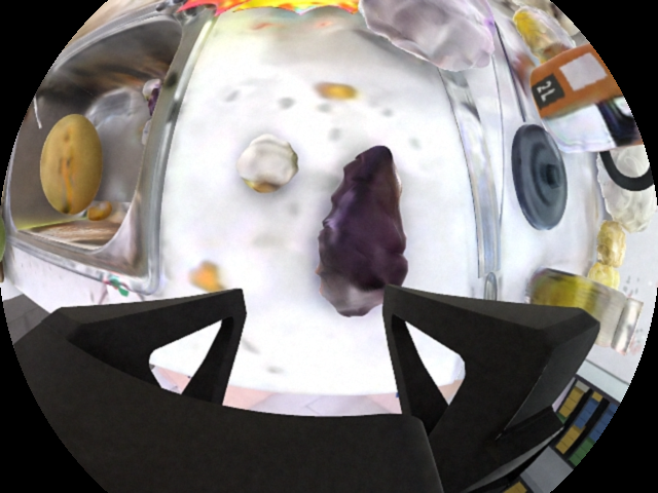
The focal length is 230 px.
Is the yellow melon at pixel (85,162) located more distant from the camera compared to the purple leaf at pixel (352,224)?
yep
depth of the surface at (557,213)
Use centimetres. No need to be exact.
20 centimetres
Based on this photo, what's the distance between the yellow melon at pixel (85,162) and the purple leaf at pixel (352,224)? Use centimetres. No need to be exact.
47 centimetres
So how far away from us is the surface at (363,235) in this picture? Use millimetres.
146 millimetres
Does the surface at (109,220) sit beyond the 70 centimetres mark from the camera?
nope
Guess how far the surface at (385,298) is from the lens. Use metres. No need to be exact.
0.09 metres
